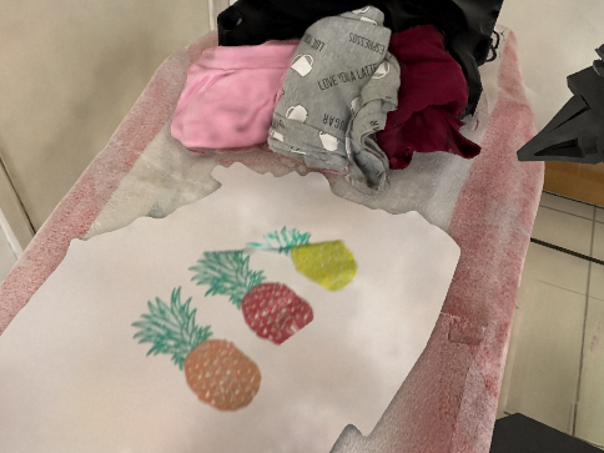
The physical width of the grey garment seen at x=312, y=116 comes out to 15.6 cm.
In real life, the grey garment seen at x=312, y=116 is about 22.7 cm long.
